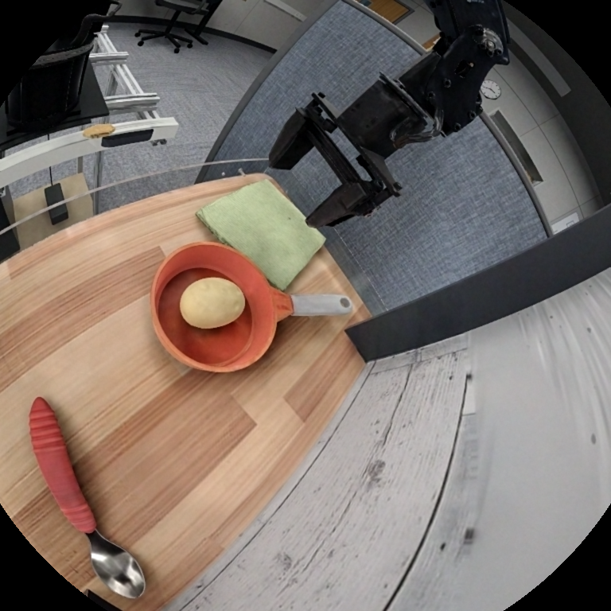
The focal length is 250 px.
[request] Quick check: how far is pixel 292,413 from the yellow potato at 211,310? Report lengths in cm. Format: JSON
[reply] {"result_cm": 10.3}
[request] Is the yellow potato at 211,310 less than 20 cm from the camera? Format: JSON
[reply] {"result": true}
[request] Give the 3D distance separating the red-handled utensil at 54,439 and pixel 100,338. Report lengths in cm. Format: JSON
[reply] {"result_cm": 6.8}
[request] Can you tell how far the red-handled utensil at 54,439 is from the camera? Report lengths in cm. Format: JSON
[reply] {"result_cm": 6.8}
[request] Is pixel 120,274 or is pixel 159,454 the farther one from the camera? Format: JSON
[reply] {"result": "pixel 120,274"}
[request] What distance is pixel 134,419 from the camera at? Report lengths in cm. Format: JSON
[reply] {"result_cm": 11.3}
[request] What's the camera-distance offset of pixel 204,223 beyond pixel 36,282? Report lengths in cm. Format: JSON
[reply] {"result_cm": 9.9}
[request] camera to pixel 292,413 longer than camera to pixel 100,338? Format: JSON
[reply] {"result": true}
